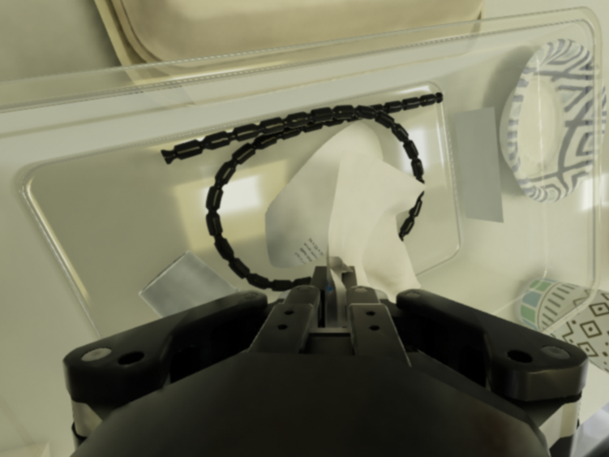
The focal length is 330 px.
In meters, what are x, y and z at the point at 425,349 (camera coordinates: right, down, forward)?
(0.044, 0.044, 0.115)

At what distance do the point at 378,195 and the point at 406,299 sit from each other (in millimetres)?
84

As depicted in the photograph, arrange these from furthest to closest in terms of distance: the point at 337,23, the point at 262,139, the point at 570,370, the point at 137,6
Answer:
the point at 262,139, the point at 337,23, the point at 137,6, the point at 570,370

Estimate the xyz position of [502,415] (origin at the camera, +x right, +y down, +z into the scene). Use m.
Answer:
(0.023, 0.021, 0.035)

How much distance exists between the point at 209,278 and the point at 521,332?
17.0 centimetres

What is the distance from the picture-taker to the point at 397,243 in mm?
228

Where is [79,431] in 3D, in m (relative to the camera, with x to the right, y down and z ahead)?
(-0.053, 0.048, 0.085)

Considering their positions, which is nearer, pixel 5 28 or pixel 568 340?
pixel 5 28

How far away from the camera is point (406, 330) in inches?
4.49

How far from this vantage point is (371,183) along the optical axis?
16.9 centimetres

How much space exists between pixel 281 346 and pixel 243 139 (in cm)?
16.4

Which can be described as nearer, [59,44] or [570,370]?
[570,370]

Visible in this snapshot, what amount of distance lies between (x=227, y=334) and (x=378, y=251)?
137 mm

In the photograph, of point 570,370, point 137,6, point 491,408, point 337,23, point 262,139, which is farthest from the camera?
point 262,139

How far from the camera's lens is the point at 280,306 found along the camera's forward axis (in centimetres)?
10.1

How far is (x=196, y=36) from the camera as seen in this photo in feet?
0.512

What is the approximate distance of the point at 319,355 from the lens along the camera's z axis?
1.47 inches

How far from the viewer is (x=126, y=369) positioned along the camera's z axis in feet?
0.262

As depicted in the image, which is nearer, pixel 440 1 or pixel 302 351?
pixel 302 351

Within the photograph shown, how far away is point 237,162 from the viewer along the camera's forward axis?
22.6 centimetres

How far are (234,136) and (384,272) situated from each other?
0.442 ft

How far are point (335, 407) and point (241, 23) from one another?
0.172 m

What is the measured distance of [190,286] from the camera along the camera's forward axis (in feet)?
0.654
